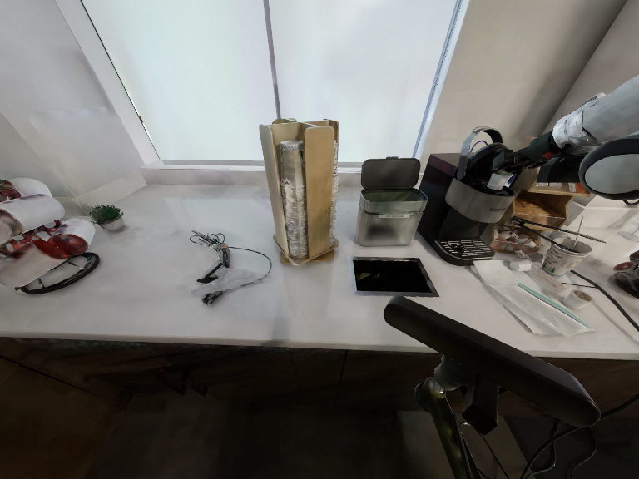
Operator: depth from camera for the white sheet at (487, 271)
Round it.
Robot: around 0.71 meters
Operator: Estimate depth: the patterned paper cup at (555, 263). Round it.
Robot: around 0.67 meters
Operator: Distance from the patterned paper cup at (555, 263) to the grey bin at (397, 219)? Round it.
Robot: around 0.55 meters
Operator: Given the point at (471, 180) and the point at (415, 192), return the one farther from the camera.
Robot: the point at (415, 192)
